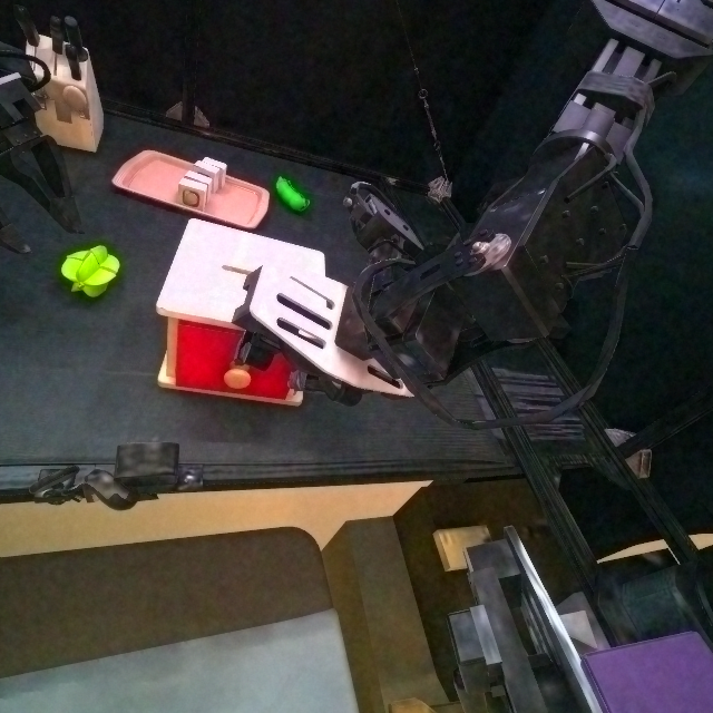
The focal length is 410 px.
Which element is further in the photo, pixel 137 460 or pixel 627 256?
pixel 137 460

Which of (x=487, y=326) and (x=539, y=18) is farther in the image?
(x=539, y=18)

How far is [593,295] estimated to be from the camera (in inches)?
28.42

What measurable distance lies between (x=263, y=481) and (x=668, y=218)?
0.67m

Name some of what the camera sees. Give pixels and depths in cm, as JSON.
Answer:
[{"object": "pink tray", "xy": [163, 171], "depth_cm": 68.3}, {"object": "sharpening steel", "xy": [78, 42], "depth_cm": 54.4}, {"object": "knife", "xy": [28, 25], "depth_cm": 51.7}]

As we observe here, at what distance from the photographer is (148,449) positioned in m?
0.32

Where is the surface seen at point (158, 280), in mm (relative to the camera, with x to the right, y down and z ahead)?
(-251, -97, 514)

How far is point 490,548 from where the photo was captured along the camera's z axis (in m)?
0.18

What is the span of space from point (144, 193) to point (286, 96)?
0.39 m

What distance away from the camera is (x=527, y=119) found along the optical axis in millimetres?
792

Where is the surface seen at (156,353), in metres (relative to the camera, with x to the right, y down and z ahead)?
(-0.217, -0.003, 0.439)

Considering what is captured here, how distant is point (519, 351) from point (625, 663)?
24.31 inches

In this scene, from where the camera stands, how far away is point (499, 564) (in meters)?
0.17

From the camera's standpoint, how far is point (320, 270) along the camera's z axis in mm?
455

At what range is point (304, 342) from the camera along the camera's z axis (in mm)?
251

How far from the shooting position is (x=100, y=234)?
1.749 feet

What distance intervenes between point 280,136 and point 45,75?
20.75 inches

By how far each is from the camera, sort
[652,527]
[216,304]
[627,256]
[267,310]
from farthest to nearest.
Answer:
[652,527] > [216,304] > [267,310] > [627,256]
